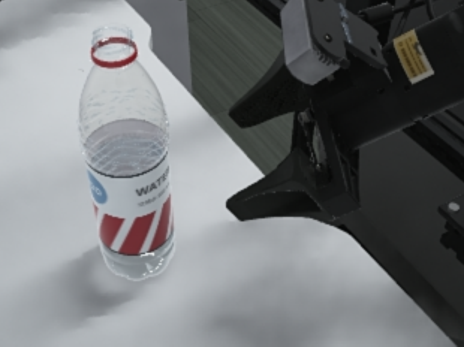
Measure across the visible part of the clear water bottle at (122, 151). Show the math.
True size ≈ 6.1 cm
Edge pixels: (83, 155), (169, 147)
Size in pixels = sqrt((169 - 83)^2 + (155 - 147)^2) = 86 px
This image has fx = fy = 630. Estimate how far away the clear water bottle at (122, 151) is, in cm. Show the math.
Distance = focal length * true size / size in pixels = 630 * 6.1 / 86 = 44.7 cm
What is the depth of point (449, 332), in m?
0.991
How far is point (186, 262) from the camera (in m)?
0.544
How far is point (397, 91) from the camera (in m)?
0.405
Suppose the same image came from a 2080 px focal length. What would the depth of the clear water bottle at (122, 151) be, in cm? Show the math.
Distance = focal length * true size / size in pixels = 2080 * 6.1 / 86 = 147.5 cm
